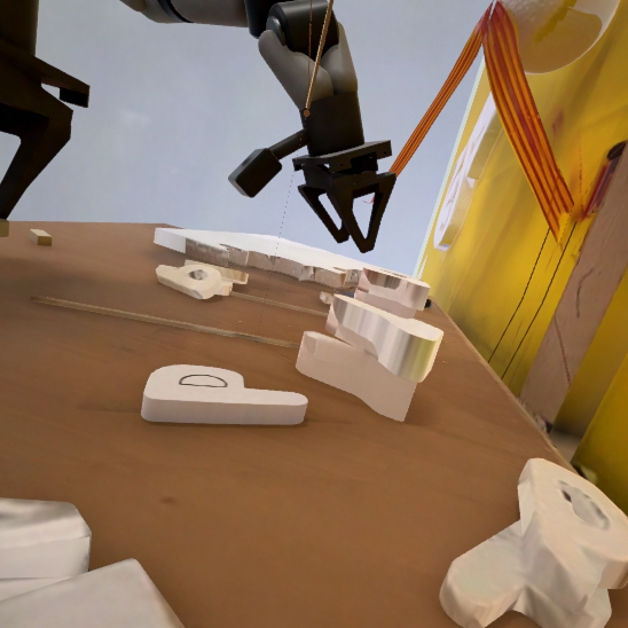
What is the depth value of the spot at [351, 75]? 31.9 centimeters
Length of the straight line joining the large white foam sheet at pixel [264, 252] and the spot at [627, 520]? 41.3 centimeters
What's the straight distance from the spot at [351, 75] over to the spot at [543, 597]? 36.7 centimeters
Which is the closer of the two, the spot at [627, 520] or the large white foam sheet at pixel [264, 252]? the spot at [627, 520]
how much further is the striped ribbon at pixel [502, 48] than the spot at [336, 367] from the cam 11.9 centimeters
I need the depth offset of the spot at [382, 210] relative to the spot at [543, 597], please. 26.5 centimeters
